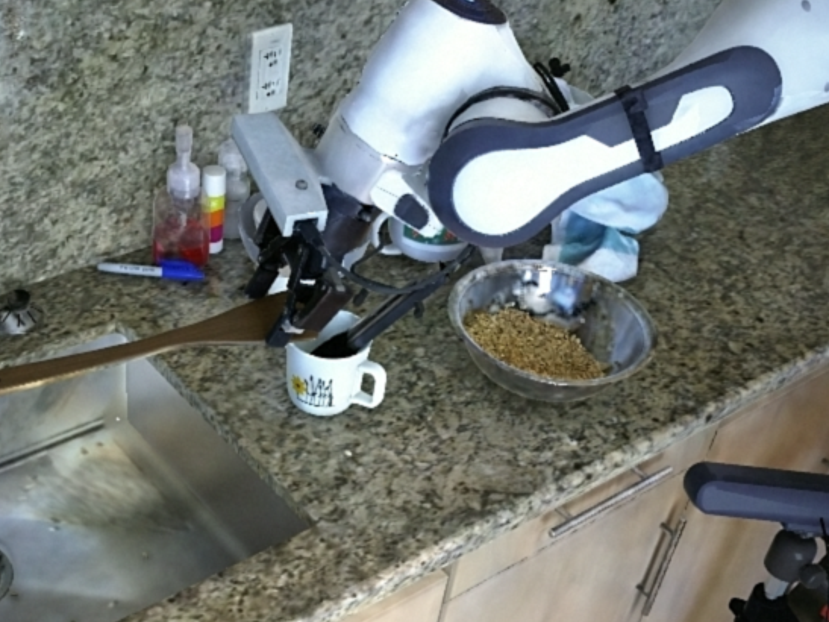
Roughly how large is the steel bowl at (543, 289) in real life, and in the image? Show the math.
True size ≈ 23.6 cm
Edges: (447, 305), (651, 357)
Apparent size = √((651 - 447)² + (357 - 305)²) = 211 px
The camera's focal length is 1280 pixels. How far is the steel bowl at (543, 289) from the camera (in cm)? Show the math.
Depth = focal length · true size / apparent size = 1280 · 23.6 / 211 = 143.2 cm
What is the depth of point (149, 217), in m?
1.623
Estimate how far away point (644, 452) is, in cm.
144.1
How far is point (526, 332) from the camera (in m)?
1.542
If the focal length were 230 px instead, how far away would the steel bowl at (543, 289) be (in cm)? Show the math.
Depth = focal length · true size / apparent size = 230 · 23.6 / 211 = 25.7 cm
